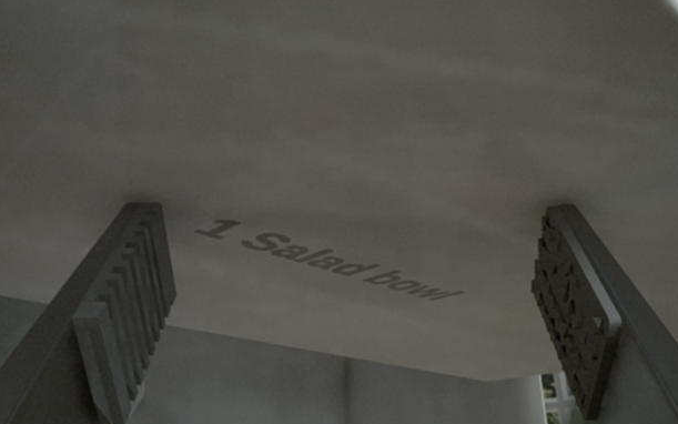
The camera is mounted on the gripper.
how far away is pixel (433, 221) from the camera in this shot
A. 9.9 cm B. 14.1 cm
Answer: B.
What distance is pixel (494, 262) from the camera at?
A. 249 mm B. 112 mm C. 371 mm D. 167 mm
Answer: D.
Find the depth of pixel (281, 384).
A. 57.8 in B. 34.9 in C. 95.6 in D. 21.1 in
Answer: D.
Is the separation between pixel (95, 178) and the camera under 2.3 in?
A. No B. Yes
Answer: A.
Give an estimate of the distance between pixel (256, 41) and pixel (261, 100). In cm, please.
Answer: 1.4 cm
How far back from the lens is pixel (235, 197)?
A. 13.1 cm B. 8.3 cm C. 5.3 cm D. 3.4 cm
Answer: A.
